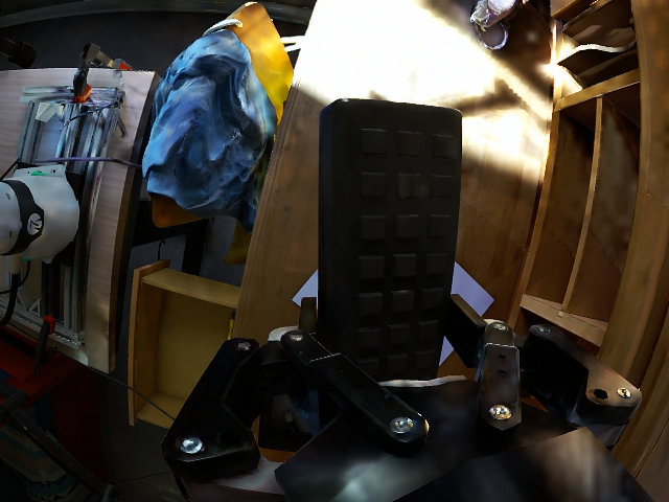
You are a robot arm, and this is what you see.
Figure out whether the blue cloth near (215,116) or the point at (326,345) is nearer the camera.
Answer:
Pretty sure it's the point at (326,345).
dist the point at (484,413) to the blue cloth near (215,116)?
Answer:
Best guess: 540 millimetres.
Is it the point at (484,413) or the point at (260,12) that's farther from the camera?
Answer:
The point at (260,12) is further away.
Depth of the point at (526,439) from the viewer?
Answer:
I'd say 65 millimetres.
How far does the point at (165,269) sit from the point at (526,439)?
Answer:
It comes to 717 millimetres.
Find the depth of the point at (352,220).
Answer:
Looks like 132 millimetres.
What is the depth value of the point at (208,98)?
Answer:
The depth is 485 millimetres.
